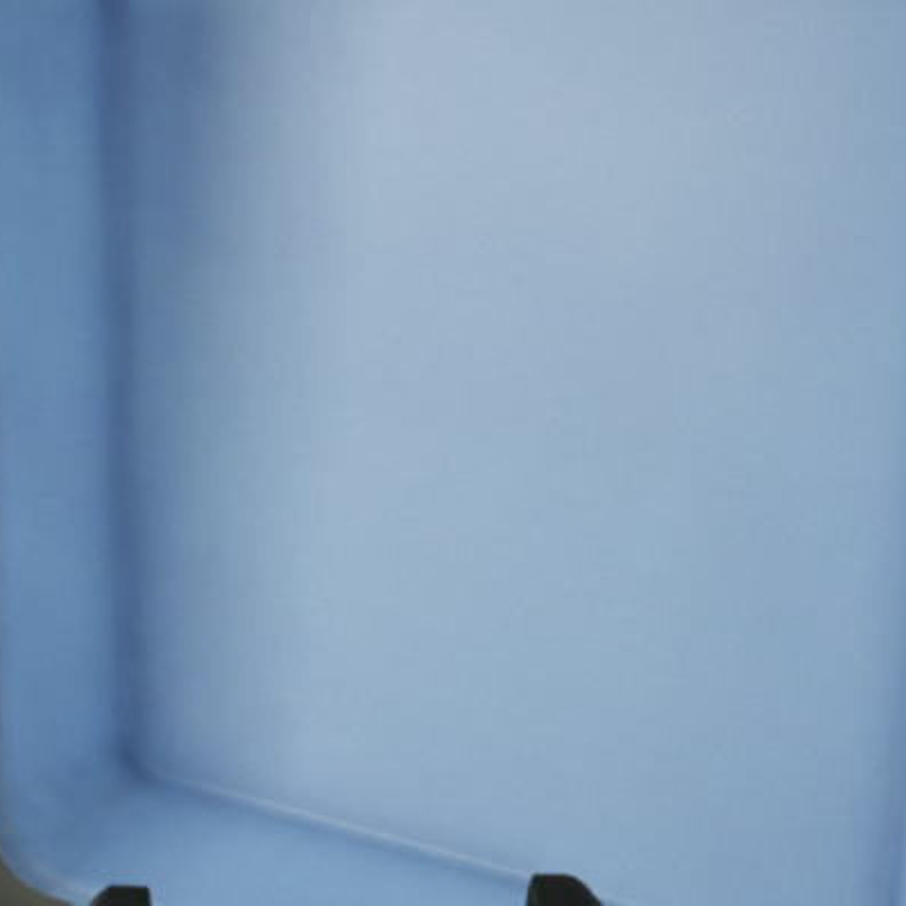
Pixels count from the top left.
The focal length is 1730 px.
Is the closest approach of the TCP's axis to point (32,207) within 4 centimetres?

no

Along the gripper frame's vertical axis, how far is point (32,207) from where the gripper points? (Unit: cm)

down 3.7 centimetres

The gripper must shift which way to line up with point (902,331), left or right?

right

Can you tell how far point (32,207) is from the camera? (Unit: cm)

34.1 centimetres

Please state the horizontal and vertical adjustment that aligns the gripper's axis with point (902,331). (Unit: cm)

right 9.3 centimetres, down 3.5 centimetres

